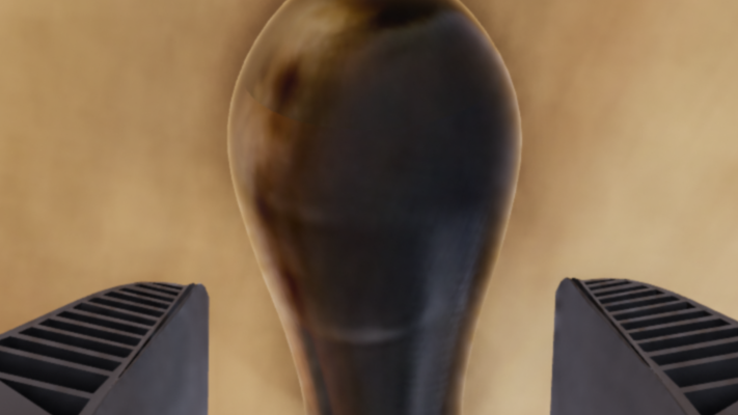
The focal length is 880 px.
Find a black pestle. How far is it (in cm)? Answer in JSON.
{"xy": [405, 120], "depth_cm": 12.1}
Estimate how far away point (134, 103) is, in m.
0.170
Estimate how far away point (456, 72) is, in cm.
12.5
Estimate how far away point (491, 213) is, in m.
0.133
